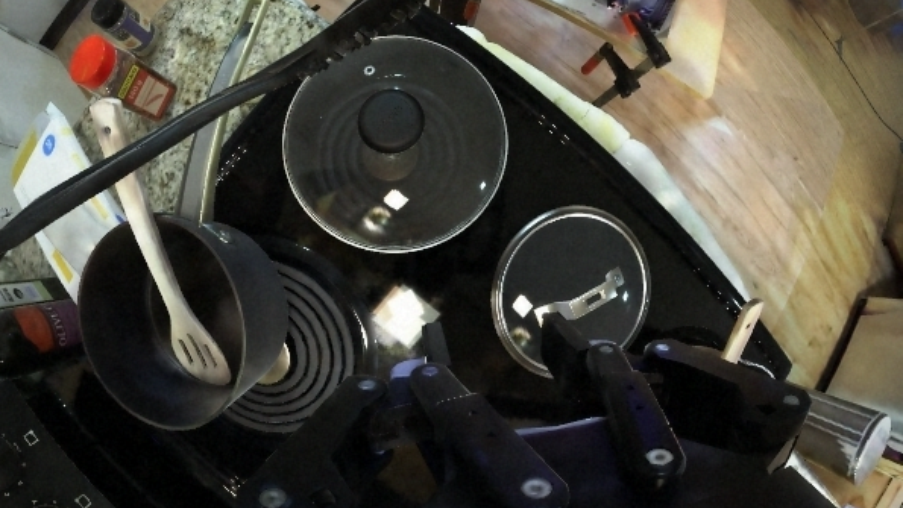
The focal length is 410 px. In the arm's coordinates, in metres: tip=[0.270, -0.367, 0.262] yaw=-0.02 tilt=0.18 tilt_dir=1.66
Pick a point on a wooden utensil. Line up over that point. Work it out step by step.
Wooden utensil: at (747, 314)
Where the gripper would land: (445, 280)
Gap right in the image: about 0.227 m
Gap up in the image: about -0.034 m
Image right, in the arm's axes = (cos(yaw), sin(yaw)) = (cos(-0.02), sin(-0.02)) = (1.000, -0.020)
Image up, in the arm's axes = (-sin(yaw), cos(yaw)) = (0.020, 1.000)
Move = gap right * image right + gap up * image up = 0.227 * (1.000, -0.020) + (-0.034) * (0.020, 1.000) = (0.226, -0.039) m
New position = tip + move = (0.270, -0.367) + (0.226, -0.039) = (0.496, -0.406) m
Distance to move = sqrt(0.226^2 + (-0.039)^2) = 0.229 m
Lined up already (within 0.02 m)? 0.229 >= 0.02, so no
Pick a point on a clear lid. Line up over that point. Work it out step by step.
Clear lid: at (404, 187)
Where the gripper would land: (445, 280)
Gap right in the image: about -0.035 m
Gap up in the image: about 0.085 m
Image right, in the arm's axes = (cos(yaw), sin(yaw)) = (cos(-0.02), sin(-0.02)) = (1.000, -0.020)
Image up, in the arm's axes = (-sin(yaw), cos(yaw)) = (0.020, 1.000)
Move = gap right * image right + gap up * image up = -0.035 * (1.000, -0.020) + 0.085 * (0.020, 1.000) = (-0.033, 0.086) m
New position = tip + move = (0.270, -0.367) + (-0.033, 0.086) = (0.237, -0.281) m
Distance to move = sqrt((-0.033)^2 + 0.086^2) = 0.092 m
Lined up already (within 0.02 m)? 0.092 >= 0.02, so no
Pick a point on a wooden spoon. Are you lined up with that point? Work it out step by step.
Wooden spoon: at (158, 261)
Where the gripper would land: (445, 280)
Gap right in the image: about -0.233 m
Gap up in the image: about 0.030 m
Image right, in the arm's axes = (cos(yaw), sin(yaw)) = (cos(-0.02), sin(-0.02)) = (1.000, -0.020)
Image up, in the arm's axes = (-sin(yaw), cos(yaw)) = (0.020, 1.000)
Move = gap right * image right + gap up * image up = -0.233 * (1.000, -0.020) + 0.030 * (0.020, 1.000) = (-0.232, 0.035) m
New position = tip + move = (0.270, -0.367) + (-0.232, 0.035) = (0.038, -0.332) m
Distance to move = sqrt((-0.232)^2 + 0.035^2) = 0.235 m
Lined up (within 0.02 m)? 0.235 >= 0.02, so no
